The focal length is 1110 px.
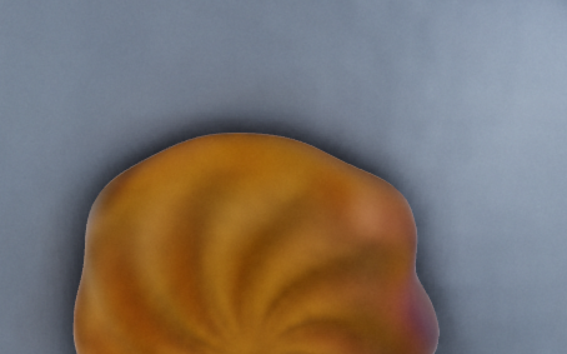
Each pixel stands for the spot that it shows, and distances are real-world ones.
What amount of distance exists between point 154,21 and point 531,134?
46mm

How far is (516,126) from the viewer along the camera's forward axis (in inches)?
5.21

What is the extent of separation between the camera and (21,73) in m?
0.125

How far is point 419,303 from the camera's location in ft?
0.428

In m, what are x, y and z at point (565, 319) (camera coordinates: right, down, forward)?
(0.035, 0.018, 0.142)

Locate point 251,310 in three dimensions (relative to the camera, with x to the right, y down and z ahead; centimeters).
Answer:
(-0.4, 1.5, 12.2)

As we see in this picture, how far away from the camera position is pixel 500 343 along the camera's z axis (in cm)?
14.2

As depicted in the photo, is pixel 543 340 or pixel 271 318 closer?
pixel 271 318

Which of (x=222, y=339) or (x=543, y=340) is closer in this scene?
(x=222, y=339)

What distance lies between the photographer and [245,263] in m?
0.122

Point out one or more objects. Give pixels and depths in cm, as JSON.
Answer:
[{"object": "orange swirl cookie", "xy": [230, 268], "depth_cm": 12.1}]

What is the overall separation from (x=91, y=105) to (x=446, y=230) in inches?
1.78

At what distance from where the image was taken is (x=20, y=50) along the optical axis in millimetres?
124

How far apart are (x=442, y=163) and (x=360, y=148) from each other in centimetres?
1.0

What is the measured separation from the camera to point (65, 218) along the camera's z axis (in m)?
0.132

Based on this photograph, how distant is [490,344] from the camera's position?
142 millimetres
